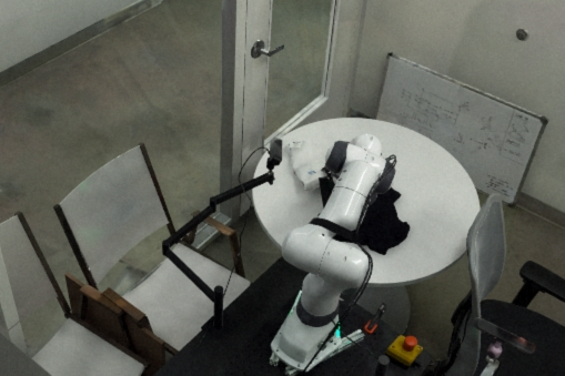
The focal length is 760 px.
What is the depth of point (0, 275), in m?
2.487
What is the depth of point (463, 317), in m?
2.896
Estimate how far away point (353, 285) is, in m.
2.052
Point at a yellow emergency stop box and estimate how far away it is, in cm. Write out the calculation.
Position in the image: (395, 358)
Endpoints: (390, 345), (422, 364)
Apparent size = √((422 − 390)² + (364 − 345)²) = 37 px
Real size ≈ 11.2 cm
Depth = focal length × real size / apparent size = 760 × 11.2 / 37 = 230.1 cm
